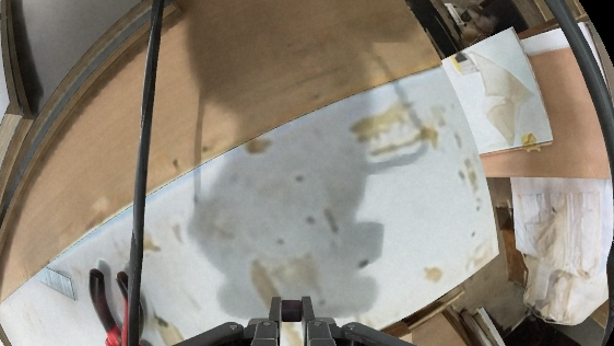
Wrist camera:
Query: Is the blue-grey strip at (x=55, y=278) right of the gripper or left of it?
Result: left
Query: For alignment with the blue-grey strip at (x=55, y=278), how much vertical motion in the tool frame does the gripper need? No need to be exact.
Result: down: 0.02 metres
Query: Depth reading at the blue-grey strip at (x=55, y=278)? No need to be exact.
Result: around 0.19 metres
